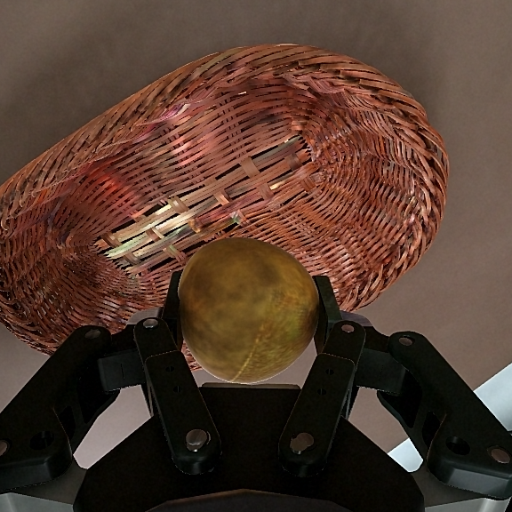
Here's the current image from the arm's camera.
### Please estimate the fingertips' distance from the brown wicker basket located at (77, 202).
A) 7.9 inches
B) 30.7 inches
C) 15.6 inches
A

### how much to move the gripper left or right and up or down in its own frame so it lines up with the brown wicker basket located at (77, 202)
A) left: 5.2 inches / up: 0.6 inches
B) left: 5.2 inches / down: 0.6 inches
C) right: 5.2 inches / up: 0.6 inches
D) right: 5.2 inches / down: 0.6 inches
B

